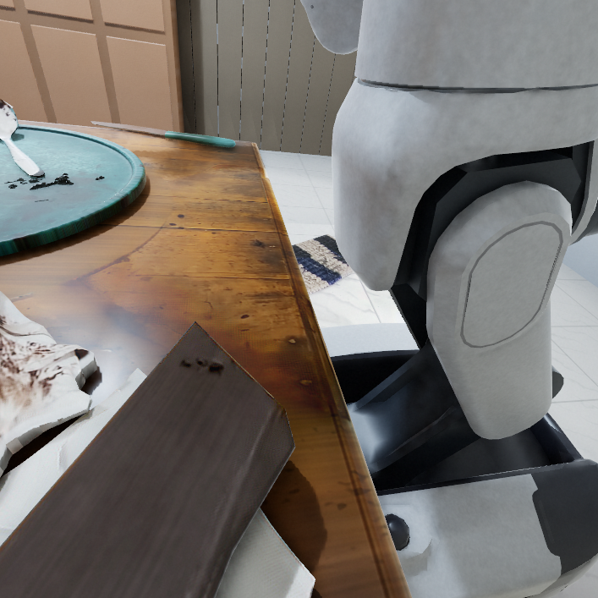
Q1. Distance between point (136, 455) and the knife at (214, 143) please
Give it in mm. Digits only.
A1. 473

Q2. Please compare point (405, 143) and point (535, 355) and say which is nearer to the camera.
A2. point (405, 143)

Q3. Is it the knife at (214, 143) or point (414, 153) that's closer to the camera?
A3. point (414, 153)

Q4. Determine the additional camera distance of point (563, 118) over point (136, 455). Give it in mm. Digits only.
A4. 133

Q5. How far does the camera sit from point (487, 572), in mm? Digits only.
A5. 510

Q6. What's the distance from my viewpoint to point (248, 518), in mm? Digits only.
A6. 103

